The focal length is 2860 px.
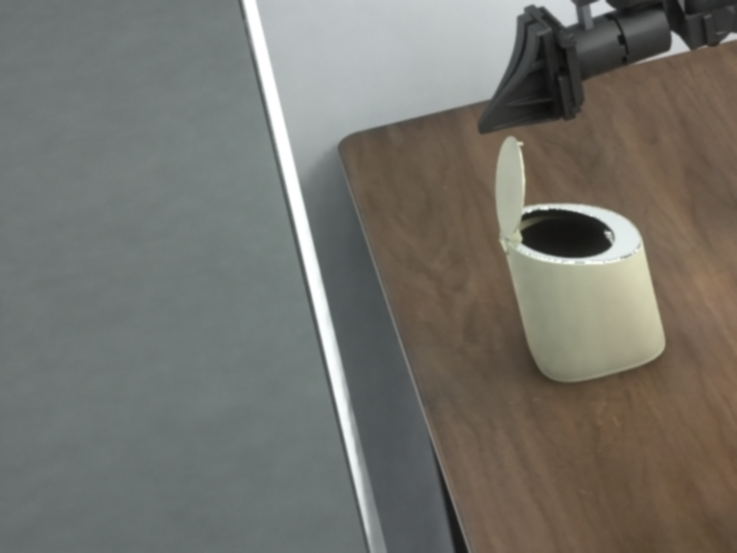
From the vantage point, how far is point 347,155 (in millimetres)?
3416

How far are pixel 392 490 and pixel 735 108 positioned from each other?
2.433ft

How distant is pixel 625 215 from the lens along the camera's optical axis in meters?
3.192

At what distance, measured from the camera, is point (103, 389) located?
4.458 m

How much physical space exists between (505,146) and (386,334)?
765mm

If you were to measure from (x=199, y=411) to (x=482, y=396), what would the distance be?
4.792ft

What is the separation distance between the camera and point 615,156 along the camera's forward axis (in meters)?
3.301

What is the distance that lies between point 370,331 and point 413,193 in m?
0.348

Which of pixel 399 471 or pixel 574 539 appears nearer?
pixel 574 539

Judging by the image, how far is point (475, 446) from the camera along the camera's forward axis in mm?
2879

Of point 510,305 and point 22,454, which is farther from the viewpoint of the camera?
point 22,454

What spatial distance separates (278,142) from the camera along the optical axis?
2697 millimetres

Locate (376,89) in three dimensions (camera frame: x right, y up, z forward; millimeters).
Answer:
(10, 225, 3441)

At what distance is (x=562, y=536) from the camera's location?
2.734 m

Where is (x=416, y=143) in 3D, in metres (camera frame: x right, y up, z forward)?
(0.057, 0.158, 3.410)

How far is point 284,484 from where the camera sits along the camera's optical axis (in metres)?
4.163

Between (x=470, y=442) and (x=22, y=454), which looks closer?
(x=470, y=442)
